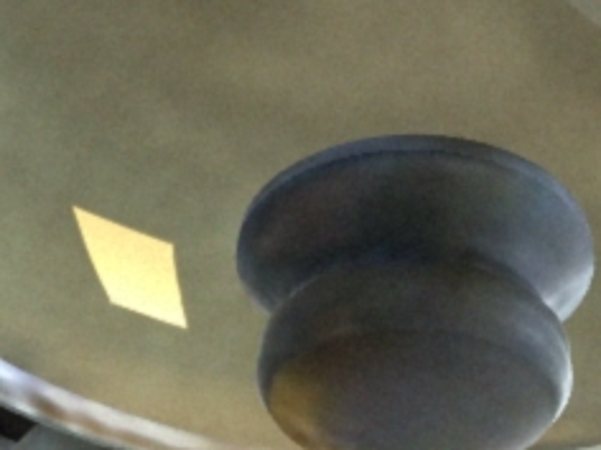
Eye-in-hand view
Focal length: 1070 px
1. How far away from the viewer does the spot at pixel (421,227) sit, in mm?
163 mm
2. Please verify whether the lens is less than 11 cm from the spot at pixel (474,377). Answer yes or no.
no
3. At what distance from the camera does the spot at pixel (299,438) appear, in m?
0.176 m
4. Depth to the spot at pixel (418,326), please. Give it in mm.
151 mm
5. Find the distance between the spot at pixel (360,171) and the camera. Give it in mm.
164 mm
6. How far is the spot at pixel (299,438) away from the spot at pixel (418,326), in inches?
1.4 in
